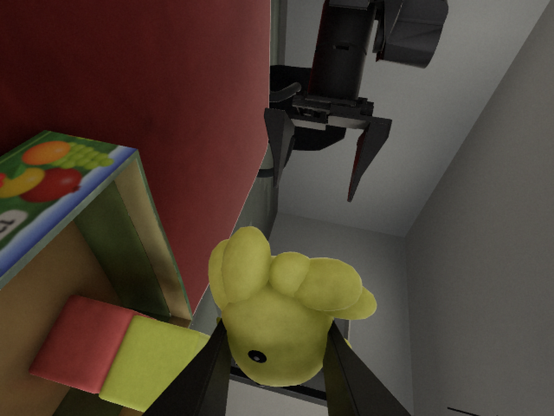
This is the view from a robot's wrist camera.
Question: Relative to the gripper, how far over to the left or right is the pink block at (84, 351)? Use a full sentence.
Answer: The left-right offset of the pink block at (84, 351) with respect to the end effector is 15.2 centimetres left.

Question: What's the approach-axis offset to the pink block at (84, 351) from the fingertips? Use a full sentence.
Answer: The along-axis distance from the fingertips to the pink block at (84, 351) works out to 5.9 centimetres.

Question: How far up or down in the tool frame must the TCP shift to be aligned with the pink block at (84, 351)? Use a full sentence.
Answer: The up/down move of the end effector in its own frame that lines it up with the pink block at (84, 351) is 7.4 centimetres down.

